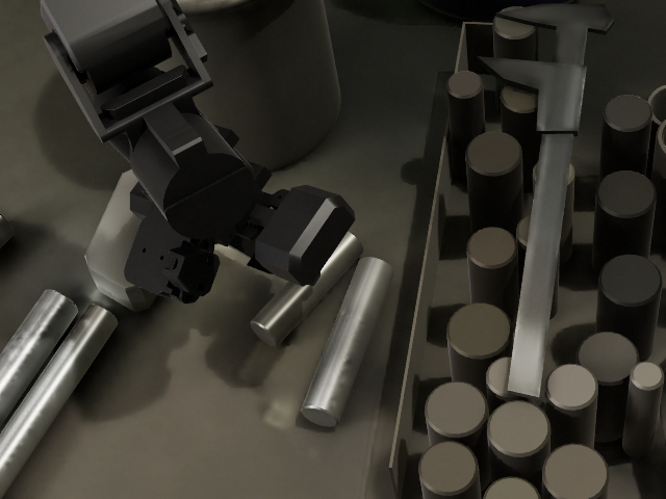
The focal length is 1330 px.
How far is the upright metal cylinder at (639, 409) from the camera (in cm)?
83.1
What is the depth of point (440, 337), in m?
0.973
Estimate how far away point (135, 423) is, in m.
0.965
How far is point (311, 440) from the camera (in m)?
0.939
